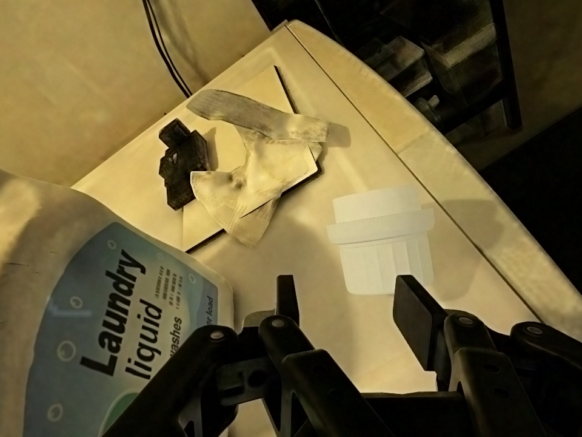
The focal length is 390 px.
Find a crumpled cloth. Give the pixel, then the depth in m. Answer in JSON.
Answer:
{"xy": [265, 157], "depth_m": 0.464}

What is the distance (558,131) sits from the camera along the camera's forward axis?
1.435m

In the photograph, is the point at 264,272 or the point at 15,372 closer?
the point at 15,372

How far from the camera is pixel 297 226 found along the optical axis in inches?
15.16

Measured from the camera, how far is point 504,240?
267 millimetres

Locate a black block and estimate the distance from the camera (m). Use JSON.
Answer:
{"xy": [181, 149], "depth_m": 0.548}

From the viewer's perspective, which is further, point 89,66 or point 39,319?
point 89,66

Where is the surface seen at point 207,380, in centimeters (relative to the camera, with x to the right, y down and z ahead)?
(-2.2, 4.2, 9.9)

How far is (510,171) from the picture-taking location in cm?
144.5

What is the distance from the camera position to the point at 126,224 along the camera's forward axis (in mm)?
283

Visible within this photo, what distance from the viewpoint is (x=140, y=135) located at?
762 mm

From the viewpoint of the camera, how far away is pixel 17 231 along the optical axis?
21.1 centimetres

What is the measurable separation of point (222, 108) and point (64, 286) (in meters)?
0.231

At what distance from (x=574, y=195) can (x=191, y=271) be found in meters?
1.392

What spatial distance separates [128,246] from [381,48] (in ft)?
3.889

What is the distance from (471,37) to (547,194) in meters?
0.581

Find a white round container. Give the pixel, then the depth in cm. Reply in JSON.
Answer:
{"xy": [378, 246], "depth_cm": 23.9}

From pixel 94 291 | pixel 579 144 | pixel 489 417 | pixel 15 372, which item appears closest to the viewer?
pixel 489 417

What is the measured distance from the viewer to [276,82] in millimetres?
575

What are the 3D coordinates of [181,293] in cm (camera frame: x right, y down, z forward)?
(-8.6, 5.8, 29.9)
